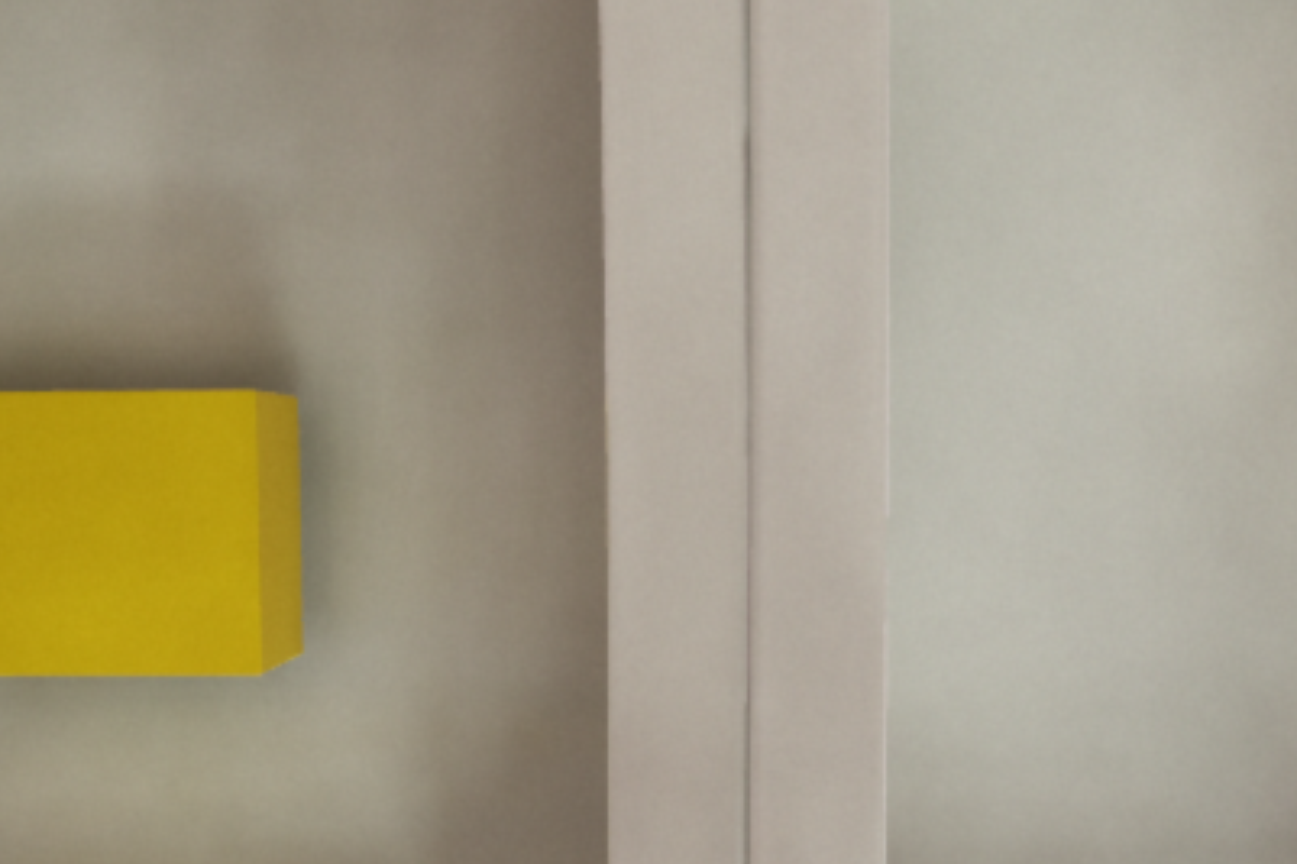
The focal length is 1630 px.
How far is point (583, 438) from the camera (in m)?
0.204
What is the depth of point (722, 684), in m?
0.128
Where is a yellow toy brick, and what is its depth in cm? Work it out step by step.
Pixel: (198, 551)
Edges: (66, 391), (69, 675)
Span in the image = sqrt((69 - 66)**2 + (675 - 391)**2) = 284 px
Real span ~ 3.2 cm
Depth = focal length * real span / span in the image = 1630 * 3.2 / 284 = 18.4 cm
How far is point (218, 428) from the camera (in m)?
0.181
